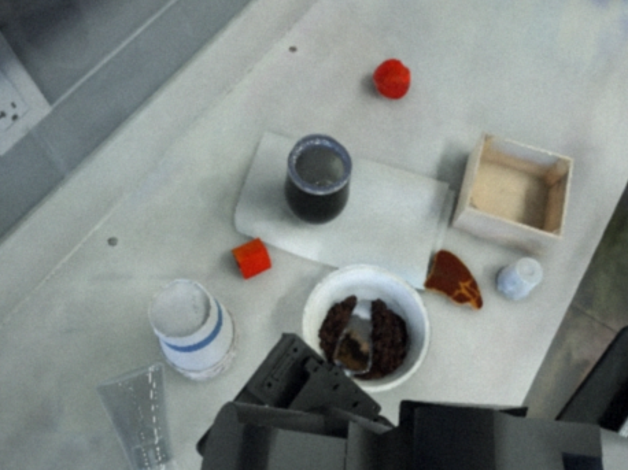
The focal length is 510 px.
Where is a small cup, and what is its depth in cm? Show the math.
Location: (518, 278)
Edges: (501, 293), (535, 260)
Apparent size = sqrt((535 - 501)^2 + (293 - 260)^2) = 47 px
Actual size ≈ 6.4 cm
Distance = focal length * actual size / apparent size = 510 * 6.4 / 47 = 69.4 cm
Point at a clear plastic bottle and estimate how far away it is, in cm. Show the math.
Location: (141, 414)
Edges: (126, 370), (166, 463)
Apparent size = sqrt((166 - 126)^2 + (463 - 370)^2) = 101 px
Actual size ≈ 11.1 cm
Distance = focal length * actual size / apparent size = 510 * 11.1 / 101 = 56.0 cm
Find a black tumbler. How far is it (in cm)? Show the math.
Location: (322, 203)
Edges: (283, 194), (347, 201)
Apparent size = sqrt((347 - 283)^2 + (201 - 194)^2) = 64 px
Actual size ≈ 8.4 cm
Distance = focal length * actual size / apparent size = 510 * 8.4 / 64 = 66.9 cm
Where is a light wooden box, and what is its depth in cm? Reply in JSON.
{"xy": [509, 211], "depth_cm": 75.1}
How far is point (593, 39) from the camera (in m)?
0.912
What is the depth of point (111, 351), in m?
0.640
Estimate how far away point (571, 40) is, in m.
0.907
